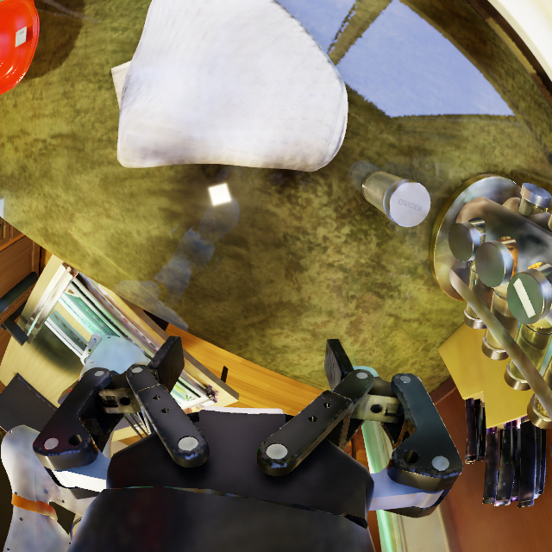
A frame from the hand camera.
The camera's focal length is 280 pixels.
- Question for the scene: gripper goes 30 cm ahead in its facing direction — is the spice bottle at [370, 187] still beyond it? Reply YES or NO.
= NO
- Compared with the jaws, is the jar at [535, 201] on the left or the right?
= right
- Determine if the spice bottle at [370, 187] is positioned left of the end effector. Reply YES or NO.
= NO
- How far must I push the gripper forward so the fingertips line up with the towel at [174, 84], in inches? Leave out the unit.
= 3.0
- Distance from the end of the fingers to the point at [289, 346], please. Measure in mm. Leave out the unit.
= 273
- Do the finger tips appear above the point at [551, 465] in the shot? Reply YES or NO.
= YES
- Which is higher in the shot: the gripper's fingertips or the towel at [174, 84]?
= the towel at [174, 84]
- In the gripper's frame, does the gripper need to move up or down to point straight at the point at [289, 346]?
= down
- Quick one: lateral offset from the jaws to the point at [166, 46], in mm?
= left: 90
